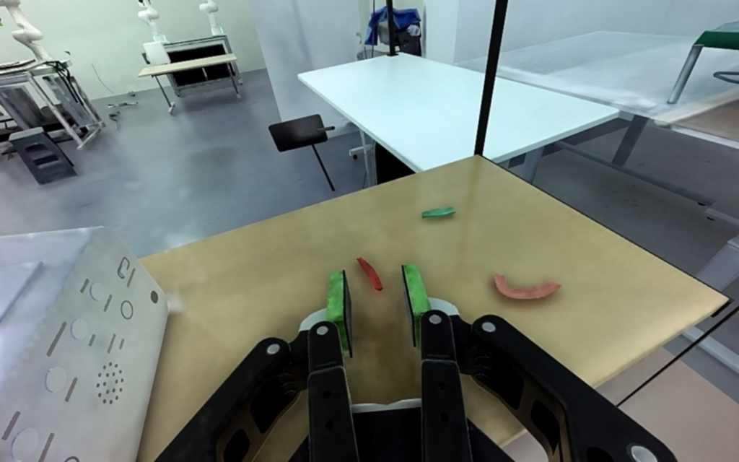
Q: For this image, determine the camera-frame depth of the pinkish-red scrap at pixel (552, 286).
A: approximately 16.2 cm
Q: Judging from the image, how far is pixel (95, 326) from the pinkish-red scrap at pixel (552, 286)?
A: approximately 21.6 cm
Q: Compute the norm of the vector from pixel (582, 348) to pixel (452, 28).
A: approximately 195.7 cm
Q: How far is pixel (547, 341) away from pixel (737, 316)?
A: approximately 177.8 cm
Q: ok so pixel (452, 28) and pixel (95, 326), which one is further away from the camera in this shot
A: pixel (452, 28)
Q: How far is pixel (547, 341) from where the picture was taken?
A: approximately 14.2 cm
